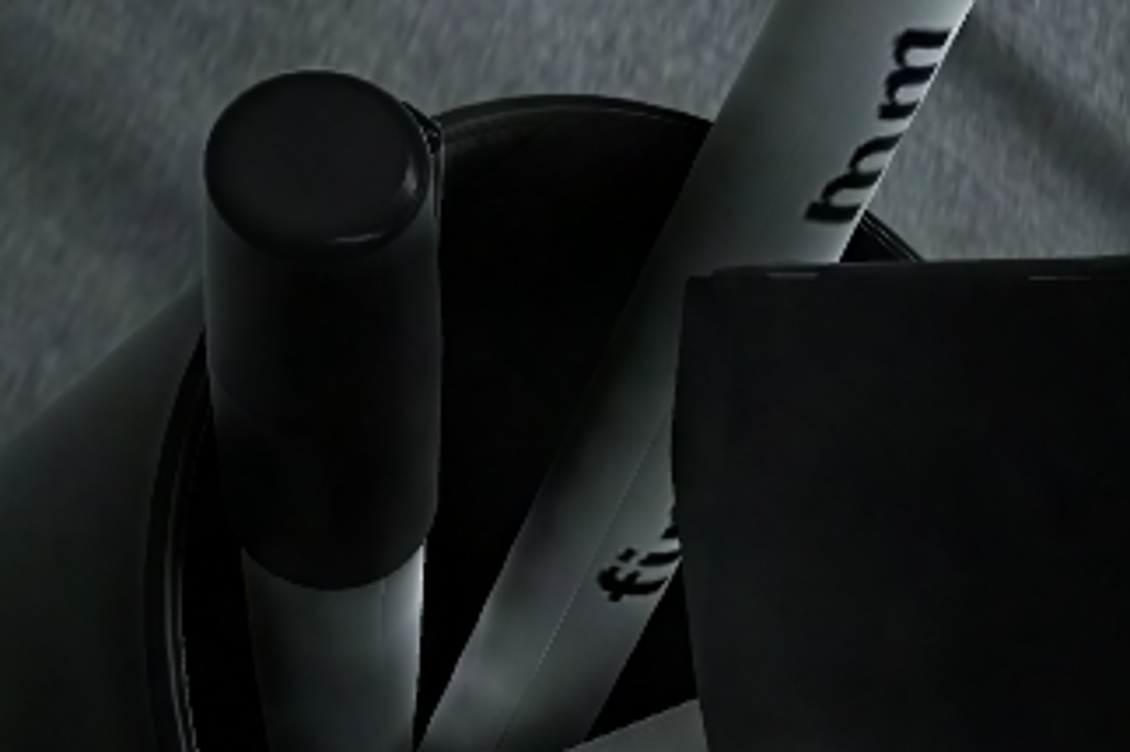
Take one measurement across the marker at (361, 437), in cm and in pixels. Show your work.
Actual span ~ 1.3 cm
Edge pixels: (217, 437), (440, 437)
Apparent span = 440 - 217 = 223 px
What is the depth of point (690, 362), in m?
0.12
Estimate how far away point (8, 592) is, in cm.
17.7
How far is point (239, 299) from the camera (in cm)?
13.2
